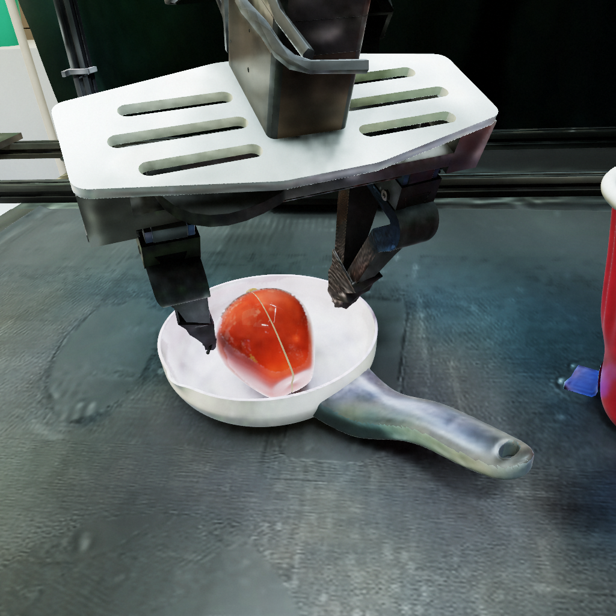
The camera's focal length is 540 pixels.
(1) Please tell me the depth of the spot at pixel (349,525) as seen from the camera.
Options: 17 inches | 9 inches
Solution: 9 inches
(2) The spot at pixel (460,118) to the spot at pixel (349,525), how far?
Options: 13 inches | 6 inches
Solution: 6 inches
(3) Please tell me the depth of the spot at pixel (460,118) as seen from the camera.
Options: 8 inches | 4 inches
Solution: 8 inches
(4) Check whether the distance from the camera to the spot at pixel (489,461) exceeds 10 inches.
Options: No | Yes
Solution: No
